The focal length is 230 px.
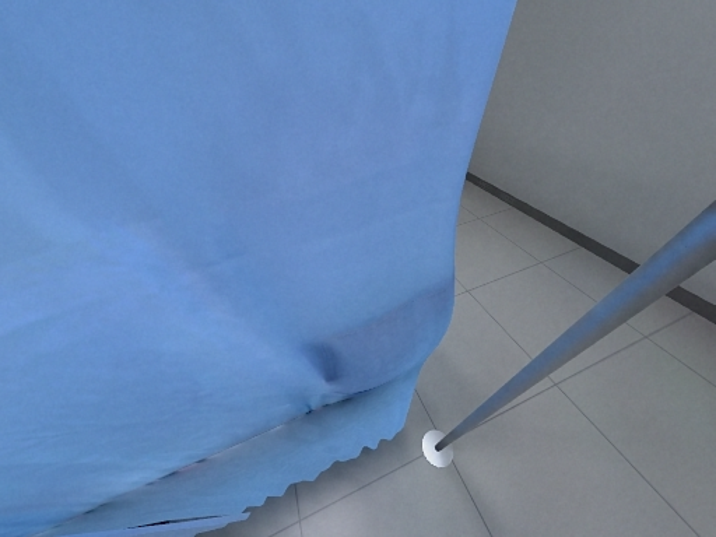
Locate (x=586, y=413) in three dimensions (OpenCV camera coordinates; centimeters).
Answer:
(96.9, 61.3, 96.9)

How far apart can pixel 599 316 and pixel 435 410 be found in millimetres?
999

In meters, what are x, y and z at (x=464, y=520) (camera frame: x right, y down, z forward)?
(0.368, 0.869, 0.787)

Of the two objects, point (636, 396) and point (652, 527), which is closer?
point (652, 527)

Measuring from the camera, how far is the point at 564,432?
93.0 cm

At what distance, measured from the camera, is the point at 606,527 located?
29.62 inches

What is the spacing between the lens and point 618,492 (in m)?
0.804

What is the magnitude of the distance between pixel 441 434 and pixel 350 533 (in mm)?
464

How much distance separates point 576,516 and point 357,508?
74.6 centimetres

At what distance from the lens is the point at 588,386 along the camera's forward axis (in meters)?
1.036

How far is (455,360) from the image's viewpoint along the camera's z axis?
1.164 metres

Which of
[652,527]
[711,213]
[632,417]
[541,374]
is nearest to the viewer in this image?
[711,213]

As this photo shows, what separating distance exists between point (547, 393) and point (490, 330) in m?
0.342

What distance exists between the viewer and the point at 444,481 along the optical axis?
2.817 ft

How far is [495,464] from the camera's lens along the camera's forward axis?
879mm

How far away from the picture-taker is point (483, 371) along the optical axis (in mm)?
1116

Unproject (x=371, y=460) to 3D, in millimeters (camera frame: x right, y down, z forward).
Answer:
(53, 771, 917)

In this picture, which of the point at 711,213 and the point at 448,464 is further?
the point at 448,464

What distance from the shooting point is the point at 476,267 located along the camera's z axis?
158.5cm

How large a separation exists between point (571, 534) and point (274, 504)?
101.4 centimetres

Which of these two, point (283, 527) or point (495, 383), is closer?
point (283, 527)

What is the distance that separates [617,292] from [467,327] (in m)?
1.188

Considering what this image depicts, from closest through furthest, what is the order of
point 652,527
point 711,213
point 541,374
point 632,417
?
point 711,213
point 541,374
point 652,527
point 632,417
